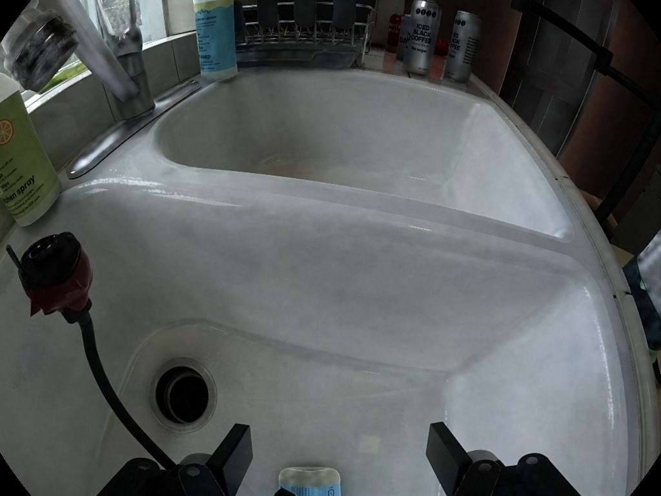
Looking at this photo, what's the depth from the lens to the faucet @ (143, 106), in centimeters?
Roughly 23.5 cm.

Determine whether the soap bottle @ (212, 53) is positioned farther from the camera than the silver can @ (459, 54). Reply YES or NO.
NO.

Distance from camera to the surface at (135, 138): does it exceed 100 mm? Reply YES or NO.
YES.

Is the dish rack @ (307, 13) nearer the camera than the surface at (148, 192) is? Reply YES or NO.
NO.

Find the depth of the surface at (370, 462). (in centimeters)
Roughly 25.1 cm.

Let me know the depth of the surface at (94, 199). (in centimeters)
Roughly 17.6 cm.

